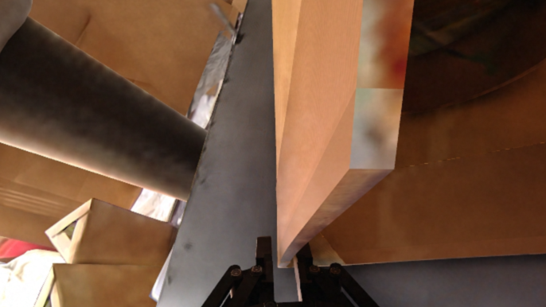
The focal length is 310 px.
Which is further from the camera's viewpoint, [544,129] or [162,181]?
[162,181]

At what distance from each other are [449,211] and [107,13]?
66.24 inches

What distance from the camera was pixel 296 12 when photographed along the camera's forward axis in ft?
0.308

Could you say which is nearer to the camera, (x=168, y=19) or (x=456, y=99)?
(x=456, y=99)

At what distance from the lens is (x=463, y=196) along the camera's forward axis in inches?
6.23

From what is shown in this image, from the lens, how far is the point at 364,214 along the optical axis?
0.585ft

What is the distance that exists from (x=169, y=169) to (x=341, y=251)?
320 mm

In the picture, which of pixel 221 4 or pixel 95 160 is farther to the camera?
pixel 221 4

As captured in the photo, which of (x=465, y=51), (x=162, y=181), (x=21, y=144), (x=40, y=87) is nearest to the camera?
(x=465, y=51)

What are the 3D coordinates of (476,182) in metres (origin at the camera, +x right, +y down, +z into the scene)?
(0.105, 0.015, 0.158)

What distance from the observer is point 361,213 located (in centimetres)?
17.9

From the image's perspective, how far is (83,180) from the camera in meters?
1.373

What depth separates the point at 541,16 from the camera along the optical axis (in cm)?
14.2

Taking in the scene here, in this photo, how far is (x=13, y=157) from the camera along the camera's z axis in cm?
129.9

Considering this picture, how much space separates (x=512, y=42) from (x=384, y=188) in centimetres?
9.9

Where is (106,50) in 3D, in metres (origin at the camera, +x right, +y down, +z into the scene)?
(-0.767, -0.474, 1.409)

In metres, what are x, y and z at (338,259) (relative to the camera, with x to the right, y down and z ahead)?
(0.038, 0.061, 0.174)

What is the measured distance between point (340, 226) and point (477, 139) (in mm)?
89

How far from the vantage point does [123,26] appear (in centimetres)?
144.5

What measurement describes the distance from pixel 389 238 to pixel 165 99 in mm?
1441

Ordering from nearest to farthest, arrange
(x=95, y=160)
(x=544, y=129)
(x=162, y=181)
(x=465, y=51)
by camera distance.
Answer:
(x=544, y=129)
(x=465, y=51)
(x=95, y=160)
(x=162, y=181)

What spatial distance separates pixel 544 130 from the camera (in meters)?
0.152

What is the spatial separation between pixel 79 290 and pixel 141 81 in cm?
93.6
